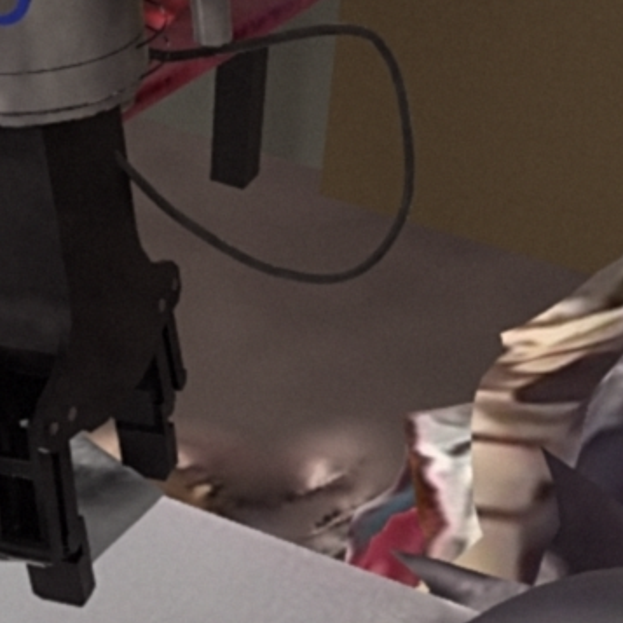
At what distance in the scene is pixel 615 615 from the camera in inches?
13.91

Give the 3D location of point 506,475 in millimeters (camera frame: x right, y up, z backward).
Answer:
(108, -91, -769)

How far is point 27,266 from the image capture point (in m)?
0.378

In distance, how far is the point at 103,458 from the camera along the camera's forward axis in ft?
1.566

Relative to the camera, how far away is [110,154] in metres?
0.391

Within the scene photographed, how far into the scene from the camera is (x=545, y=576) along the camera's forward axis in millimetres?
453

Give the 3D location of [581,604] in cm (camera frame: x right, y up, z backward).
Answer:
(7.1, -7.7, -36.3)

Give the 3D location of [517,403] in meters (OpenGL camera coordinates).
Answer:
(0.124, -0.056, -0.838)

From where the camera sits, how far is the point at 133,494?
461mm

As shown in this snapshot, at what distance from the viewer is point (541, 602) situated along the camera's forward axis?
368 mm

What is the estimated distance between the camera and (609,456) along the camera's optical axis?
2.315 feet

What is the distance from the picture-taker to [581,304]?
0.965 m

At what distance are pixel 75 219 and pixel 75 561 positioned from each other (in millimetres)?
103
